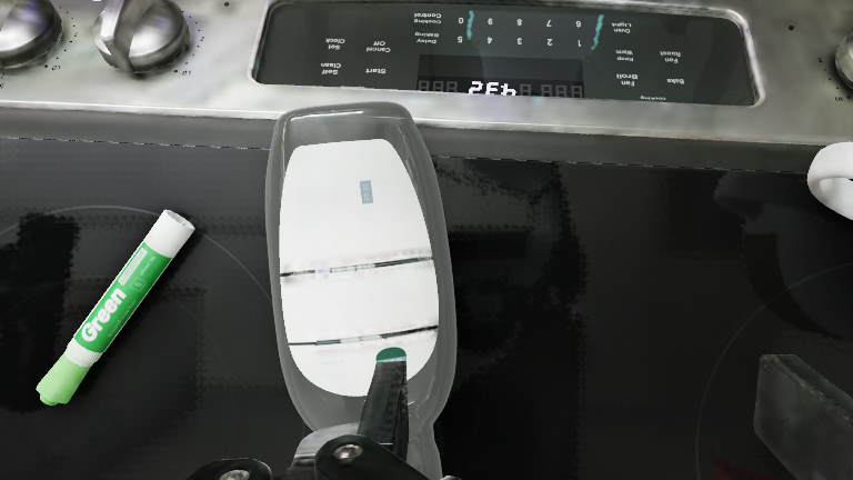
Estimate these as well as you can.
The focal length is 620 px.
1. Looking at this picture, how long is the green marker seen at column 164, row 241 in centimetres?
The true length of the green marker seen at column 164, row 241, not its pixel size, is 9.4 centimetres.
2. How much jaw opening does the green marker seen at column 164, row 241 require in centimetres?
The physical width of the green marker seen at column 164, row 241 comes out to 1.7 centimetres.
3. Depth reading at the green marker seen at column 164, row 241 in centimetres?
The green marker seen at column 164, row 241 sits 32.7 centimetres from the camera.
